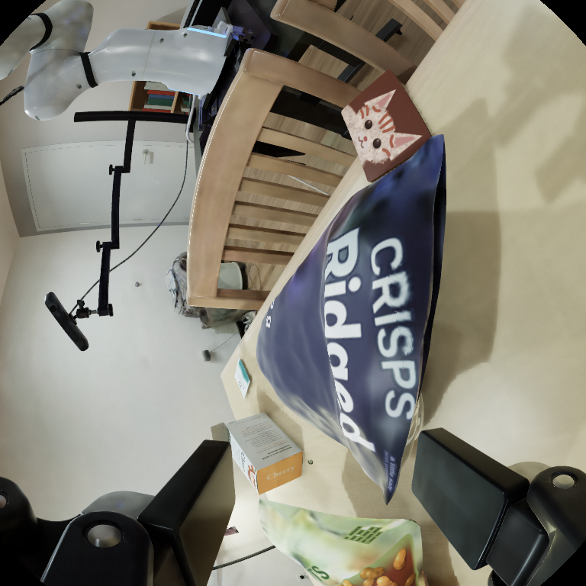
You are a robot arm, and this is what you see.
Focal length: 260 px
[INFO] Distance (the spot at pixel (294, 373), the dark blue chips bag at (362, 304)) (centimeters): 14.2
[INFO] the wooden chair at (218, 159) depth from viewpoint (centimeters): 33.4
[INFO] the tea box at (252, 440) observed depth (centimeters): 40.0
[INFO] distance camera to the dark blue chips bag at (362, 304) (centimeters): 12.9
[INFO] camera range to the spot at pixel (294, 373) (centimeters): 24.7
